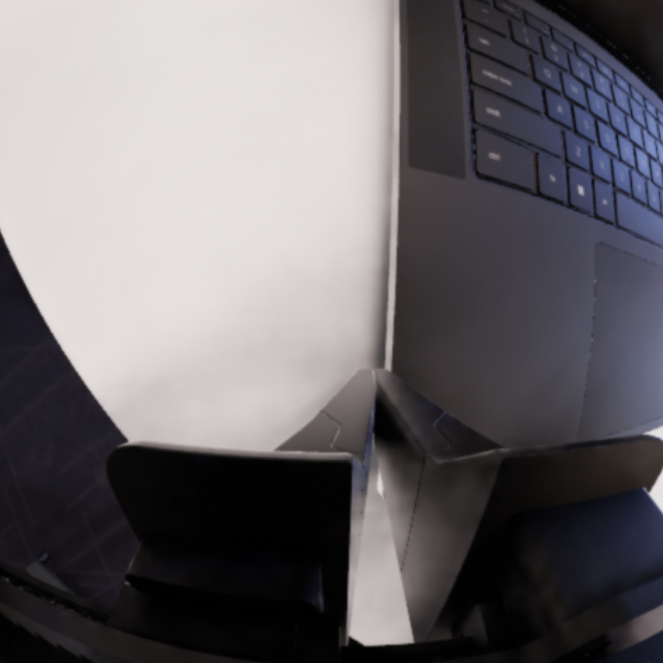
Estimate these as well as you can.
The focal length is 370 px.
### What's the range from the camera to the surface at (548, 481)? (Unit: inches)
1.3 inches

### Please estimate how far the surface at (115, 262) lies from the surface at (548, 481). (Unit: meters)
0.114 meters

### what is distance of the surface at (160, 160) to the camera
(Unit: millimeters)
95 millimeters

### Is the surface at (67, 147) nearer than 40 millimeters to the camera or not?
no

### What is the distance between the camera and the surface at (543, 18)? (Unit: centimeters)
11.1 centimeters

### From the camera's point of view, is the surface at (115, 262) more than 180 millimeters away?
no

